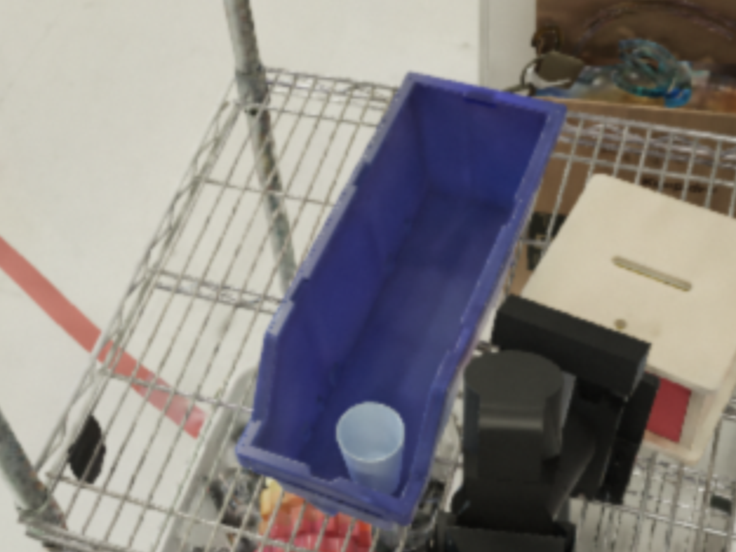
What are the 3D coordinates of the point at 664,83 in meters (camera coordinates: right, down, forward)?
(0.393, -0.260, 1.767)

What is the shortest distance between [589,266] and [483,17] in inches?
43.64

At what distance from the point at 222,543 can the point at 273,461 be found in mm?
564

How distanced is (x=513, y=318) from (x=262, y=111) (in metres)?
0.52

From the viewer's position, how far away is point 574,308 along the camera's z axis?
3.120 ft

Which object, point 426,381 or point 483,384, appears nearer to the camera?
point 483,384

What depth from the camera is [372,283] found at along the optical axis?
1.08 m

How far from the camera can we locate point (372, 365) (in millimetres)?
1059

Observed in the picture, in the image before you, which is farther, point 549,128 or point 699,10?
point 699,10

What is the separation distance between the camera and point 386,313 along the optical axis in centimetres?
108.9

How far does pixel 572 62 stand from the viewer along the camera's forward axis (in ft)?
5.23

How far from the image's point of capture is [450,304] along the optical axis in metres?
1.09

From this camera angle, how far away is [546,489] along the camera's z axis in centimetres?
74.5

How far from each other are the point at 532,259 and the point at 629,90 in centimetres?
26.2

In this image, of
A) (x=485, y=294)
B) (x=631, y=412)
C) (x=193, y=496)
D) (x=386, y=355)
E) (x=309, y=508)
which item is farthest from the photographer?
(x=193, y=496)

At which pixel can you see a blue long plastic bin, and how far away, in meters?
(426, 207), 1.156 meters

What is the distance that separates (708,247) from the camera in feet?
3.21

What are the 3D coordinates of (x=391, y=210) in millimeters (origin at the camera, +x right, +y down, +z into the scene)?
(19, -57, 1096)
